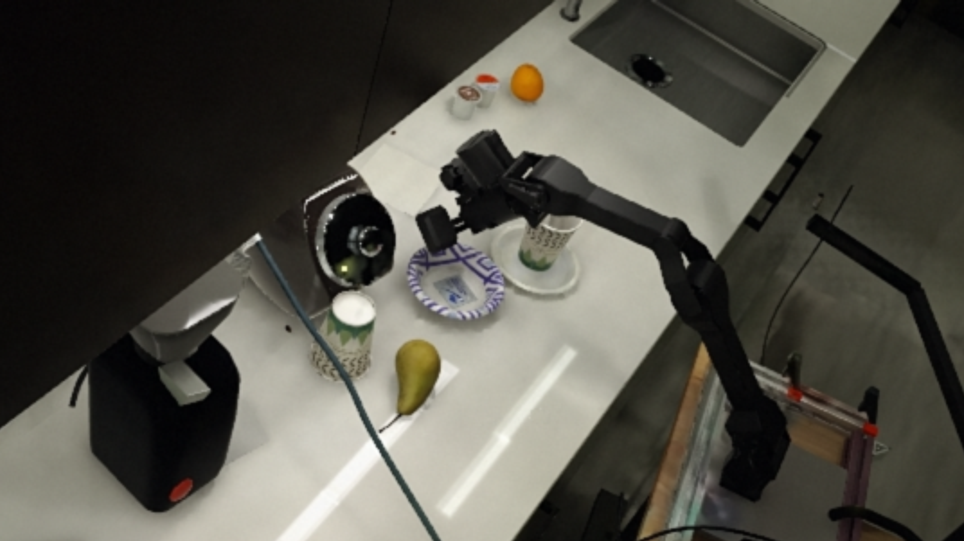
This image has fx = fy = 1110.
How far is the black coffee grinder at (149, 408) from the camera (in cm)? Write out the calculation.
Physical size ≈ 18.2 cm
Opposite edges: (88, 411), (237, 404)
Size in pixels = √((237 - 88)² + (411 - 404)²) = 149 px
Depth = focal length × physical size / size in pixels = 1110 × 18.2 / 149 = 135.6 cm
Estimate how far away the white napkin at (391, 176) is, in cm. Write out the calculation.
Physical size ≈ 12.0 cm
Opposite edges: (365, 163), (429, 195)
Size in pixels = √((429 - 365)² + (195 - 163)²) = 72 px
Depth = focal length × physical size / size in pixels = 1110 × 12.0 / 72 = 185.0 cm
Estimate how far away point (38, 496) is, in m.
1.329
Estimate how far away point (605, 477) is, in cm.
267.2
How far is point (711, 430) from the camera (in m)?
1.771
